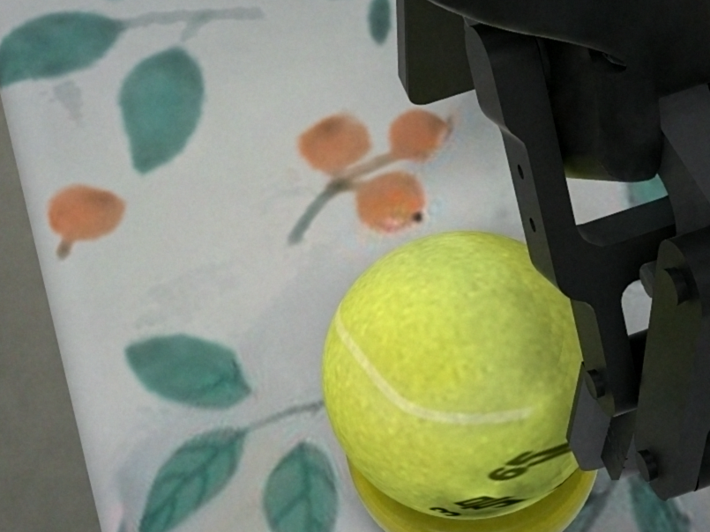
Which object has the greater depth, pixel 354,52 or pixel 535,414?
The farther one is pixel 354,52.
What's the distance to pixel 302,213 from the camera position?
The camera is 16.8 inches from pixel 302,213.
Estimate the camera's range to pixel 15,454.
Roughly 47.1 inches.
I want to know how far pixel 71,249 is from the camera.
16.8 inches or so.
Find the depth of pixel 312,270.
16.4 inches from the camera.
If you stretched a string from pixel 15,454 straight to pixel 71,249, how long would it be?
Straight line: 31.9 inches.
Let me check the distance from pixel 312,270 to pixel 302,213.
0.8 inches or so.
